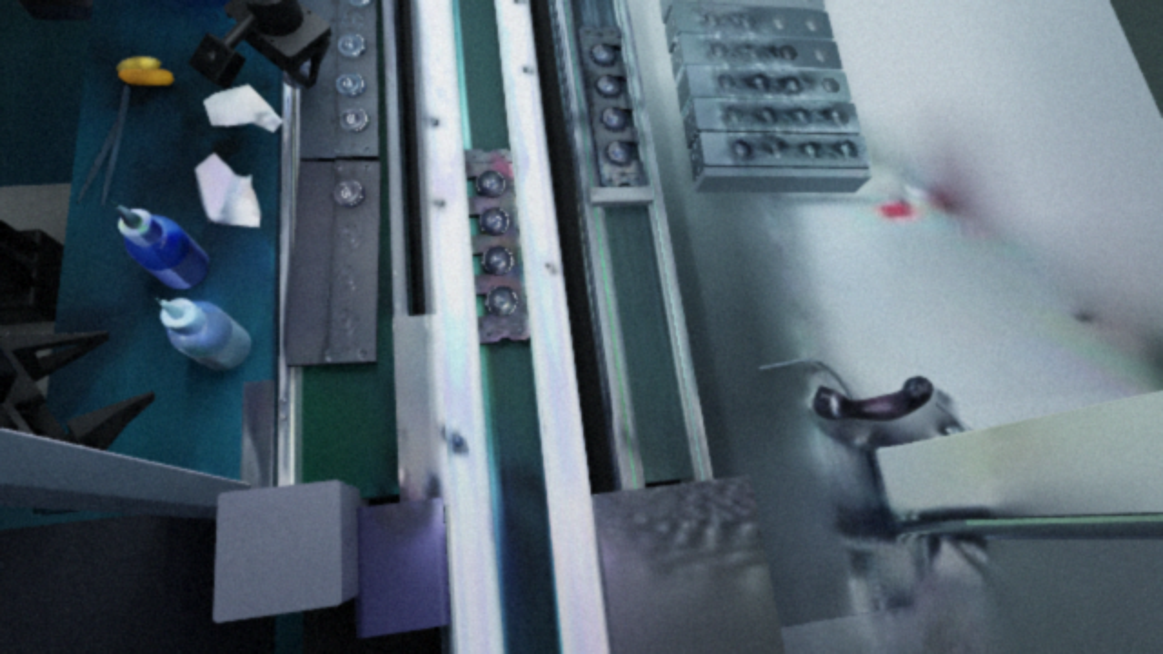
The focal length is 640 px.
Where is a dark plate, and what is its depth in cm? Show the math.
Position in the image: (349, 315)
Edges: (292, 262), (379, 264)
Span in the image = √((379 − 292)² + (264 − 262)²) = 87 px
True span ≈ 10.2 cm
Distance = focal length × true span / span in the image = 640 × 10.2 / 87 = 75.0 cm
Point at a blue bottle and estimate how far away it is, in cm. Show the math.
Position in the image: (220, 351)
Edges: (193, 357), (228, 316)
Span in the image = √((228 − 193)² + (357 − 316)²) = 54 px
True span ≈ 5.4 cm
Distance = focal length × true span / span in the image = 640 × 5.4 / 54 = 64.0 cm
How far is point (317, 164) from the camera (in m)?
0.82
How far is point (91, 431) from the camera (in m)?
0.57
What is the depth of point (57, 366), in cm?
63.4
